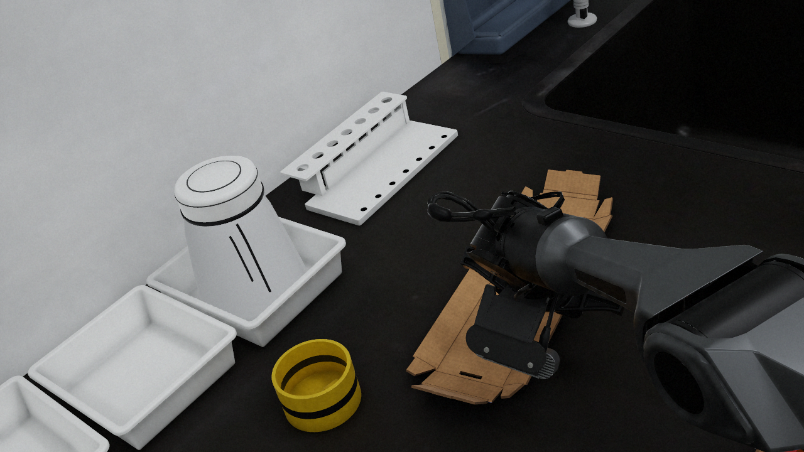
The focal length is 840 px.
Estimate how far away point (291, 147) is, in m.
1.241
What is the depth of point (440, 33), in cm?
143.9
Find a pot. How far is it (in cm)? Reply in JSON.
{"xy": [303, 392], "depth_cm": 88.9}
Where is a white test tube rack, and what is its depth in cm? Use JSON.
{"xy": [350, 184], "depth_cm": 119.1}
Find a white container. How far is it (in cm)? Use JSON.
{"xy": [209, 182], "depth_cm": 94.2}
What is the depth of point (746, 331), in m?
0.429
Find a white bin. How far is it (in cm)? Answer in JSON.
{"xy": [139, 338], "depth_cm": 101.5}
